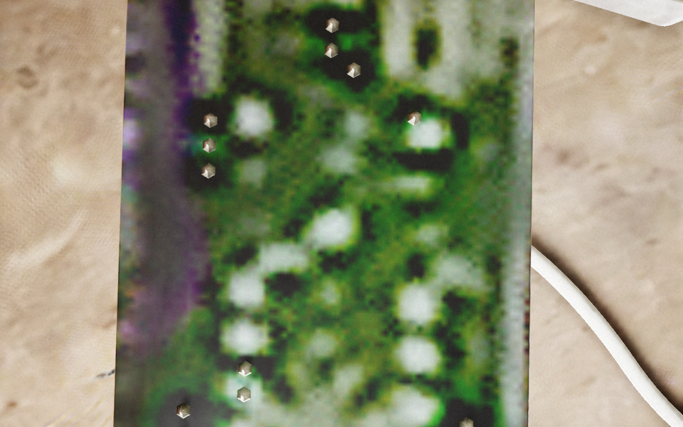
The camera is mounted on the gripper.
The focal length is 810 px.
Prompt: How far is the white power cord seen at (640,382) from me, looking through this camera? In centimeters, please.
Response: Approx. 34.2cm.

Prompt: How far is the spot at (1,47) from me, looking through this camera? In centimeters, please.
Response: Approx. 35.3cm.

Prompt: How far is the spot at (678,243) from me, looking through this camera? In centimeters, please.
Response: Approx. 34.9cm.

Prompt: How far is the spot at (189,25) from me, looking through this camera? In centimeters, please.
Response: Approx. 8.4cm.

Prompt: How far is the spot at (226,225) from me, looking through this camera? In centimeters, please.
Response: Approx. 8.3cm.

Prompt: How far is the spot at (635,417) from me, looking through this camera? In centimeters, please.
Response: Approx. 34.9cm.

